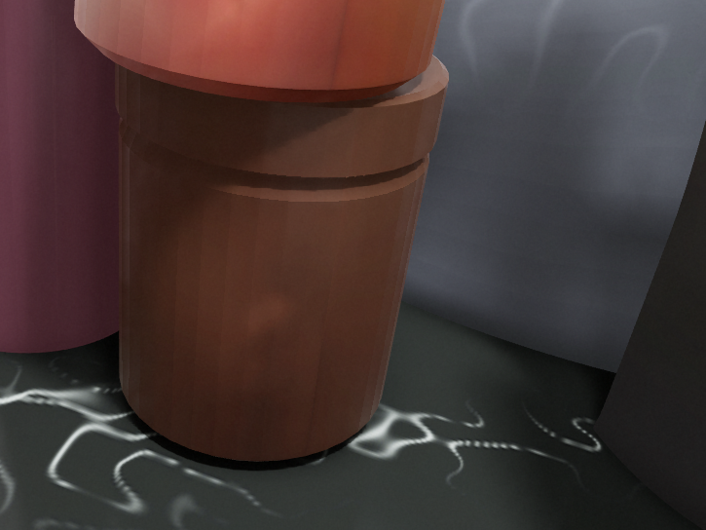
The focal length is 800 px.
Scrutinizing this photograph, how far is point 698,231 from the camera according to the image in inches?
7.73

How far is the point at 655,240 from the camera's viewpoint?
0.241 metres

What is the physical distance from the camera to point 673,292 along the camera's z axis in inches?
8.08

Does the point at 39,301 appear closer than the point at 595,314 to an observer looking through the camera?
Yes

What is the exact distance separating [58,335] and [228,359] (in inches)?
2.88

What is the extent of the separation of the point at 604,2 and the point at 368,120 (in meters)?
0.095

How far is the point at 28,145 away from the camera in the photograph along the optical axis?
0.201 m

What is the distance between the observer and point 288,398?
0.193 m

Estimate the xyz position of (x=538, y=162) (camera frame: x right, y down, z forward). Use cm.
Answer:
(5.6, -3.1, 24.3)

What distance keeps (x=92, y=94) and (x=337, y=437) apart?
0.108 meters

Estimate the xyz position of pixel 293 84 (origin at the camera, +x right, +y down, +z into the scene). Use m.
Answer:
(-0.011, -0.033, 0.147)

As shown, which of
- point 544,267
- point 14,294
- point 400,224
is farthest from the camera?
point 544,267

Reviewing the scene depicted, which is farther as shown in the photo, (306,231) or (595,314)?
(595,314)

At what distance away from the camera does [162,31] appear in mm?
144

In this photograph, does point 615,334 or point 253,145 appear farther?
point 615,334

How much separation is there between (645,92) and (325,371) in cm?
12.0

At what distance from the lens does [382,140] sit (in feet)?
0.545

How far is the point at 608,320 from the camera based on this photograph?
0.259m

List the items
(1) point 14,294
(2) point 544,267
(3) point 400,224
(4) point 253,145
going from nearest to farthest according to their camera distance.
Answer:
(4) point 253,145, (3) point 400,224, (1) point 14,294, (2) point 544,267

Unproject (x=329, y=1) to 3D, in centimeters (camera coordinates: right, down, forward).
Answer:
(-0.4, -4.7, 14.2)

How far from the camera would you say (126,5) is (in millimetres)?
146

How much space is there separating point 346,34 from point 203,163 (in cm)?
4.1

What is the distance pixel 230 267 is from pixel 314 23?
0.187 ft
